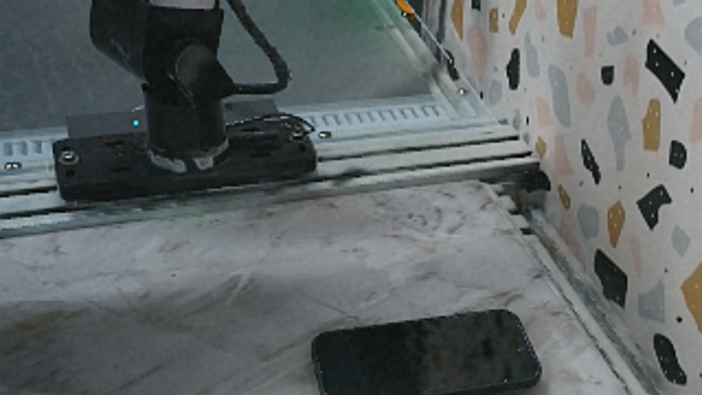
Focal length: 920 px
For the spot at pixel 428,152 versus the spot at pixel 167,325, closer to the camera is the spot at pixel 167,325.
Taking depth into account, the spot at pixel 209,244 and the spot at pixel 426,170 are 20.9 cm apart.
The spot at pixel 571,273 sits 80.8 cm from the camera.
The estimated depth of the spot at pixel 426,170 from the camera is 84.0 cm.
From where the picture was taken, the spot at pixel 209,244 is about 74.5 cm away.
The estimated distance from the spot at pixel 1,196 to the spot at pixel 428,152 is 35.3 cm.
